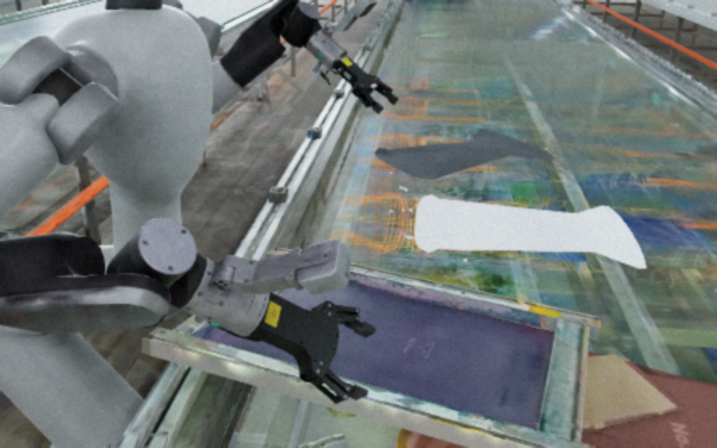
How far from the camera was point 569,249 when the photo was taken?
54.21 inches

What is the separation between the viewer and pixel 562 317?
3.513 ft

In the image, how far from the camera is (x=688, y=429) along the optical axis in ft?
2.933

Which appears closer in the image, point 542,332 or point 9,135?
point 9,135

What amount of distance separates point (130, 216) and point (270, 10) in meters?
0.616

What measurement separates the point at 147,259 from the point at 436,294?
0.623m

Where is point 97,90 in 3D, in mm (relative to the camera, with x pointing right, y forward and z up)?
(-314, 809, 161)

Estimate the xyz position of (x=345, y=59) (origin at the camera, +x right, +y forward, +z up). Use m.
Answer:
(-0.029, 1.469, 0.359)

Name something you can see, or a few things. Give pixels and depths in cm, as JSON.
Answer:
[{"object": "white flat cutout", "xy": [434, 231], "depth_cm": 144.4}, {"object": "dark grey cutout", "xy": [422, 161], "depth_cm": 186.1}]

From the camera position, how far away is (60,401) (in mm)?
1234

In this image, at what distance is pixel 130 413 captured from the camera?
1305 mm

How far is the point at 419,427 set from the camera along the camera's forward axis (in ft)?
2.587

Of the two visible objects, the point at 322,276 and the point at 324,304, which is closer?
the point at 322,276

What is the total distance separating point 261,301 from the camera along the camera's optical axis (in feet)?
2.211

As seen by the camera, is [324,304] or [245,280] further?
[324,304]

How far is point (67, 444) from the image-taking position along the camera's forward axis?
1.260 meters

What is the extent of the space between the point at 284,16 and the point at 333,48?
135 mm

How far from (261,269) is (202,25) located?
0.711 metres
